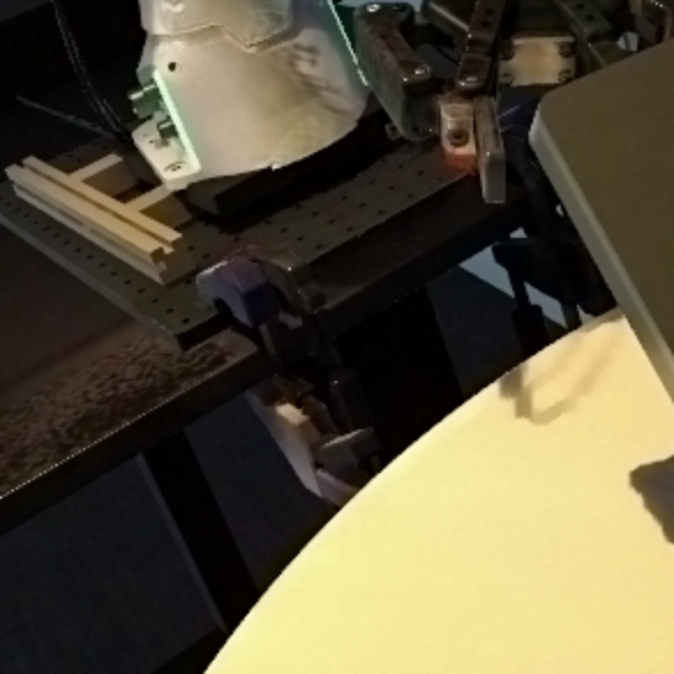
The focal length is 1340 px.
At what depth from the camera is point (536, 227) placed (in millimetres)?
938

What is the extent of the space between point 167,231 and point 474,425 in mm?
300

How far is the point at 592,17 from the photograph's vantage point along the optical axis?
0.493 m

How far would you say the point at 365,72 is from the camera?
521 mm

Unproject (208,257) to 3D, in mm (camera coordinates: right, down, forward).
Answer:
(-87, -55, 932)

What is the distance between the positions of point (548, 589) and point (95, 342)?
0.418m

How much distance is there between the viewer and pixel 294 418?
82.2cm

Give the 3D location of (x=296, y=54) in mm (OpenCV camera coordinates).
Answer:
(-28, -198, 935)

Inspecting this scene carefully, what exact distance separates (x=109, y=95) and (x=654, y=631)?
1.028 m

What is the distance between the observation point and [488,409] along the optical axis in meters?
0.723

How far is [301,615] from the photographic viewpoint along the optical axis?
63.1cm

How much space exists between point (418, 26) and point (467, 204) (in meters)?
0.387

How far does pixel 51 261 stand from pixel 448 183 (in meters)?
0.333

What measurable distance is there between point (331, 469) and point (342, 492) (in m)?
0.024

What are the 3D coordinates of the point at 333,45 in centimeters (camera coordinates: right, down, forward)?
(-0.2, -21.3, 97.3)

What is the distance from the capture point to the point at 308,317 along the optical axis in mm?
814

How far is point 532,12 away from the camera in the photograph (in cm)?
51.0

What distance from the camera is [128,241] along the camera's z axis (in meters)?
0.927
